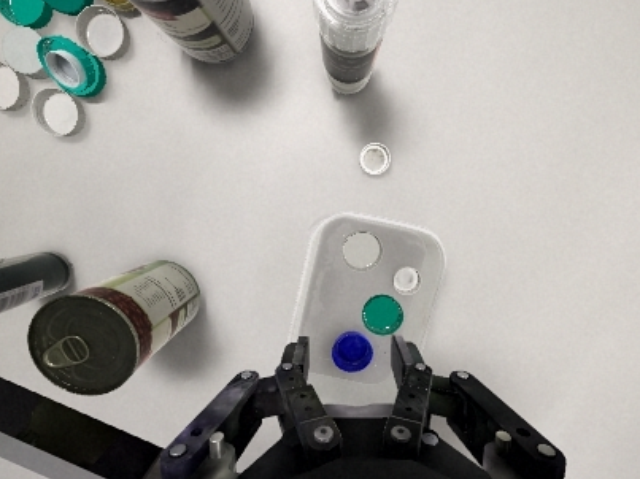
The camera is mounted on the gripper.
To point right at the point at [7, 441], I need to shift 0.38 m left and 0.18 m down.
The gripper-frame move from the fingertips to the point at [116, 376] is 0.17 m left, 0.03 m down and 0.02 m forward.
The distance from the camera to the green cap at [389, 311] is 0.34 m.
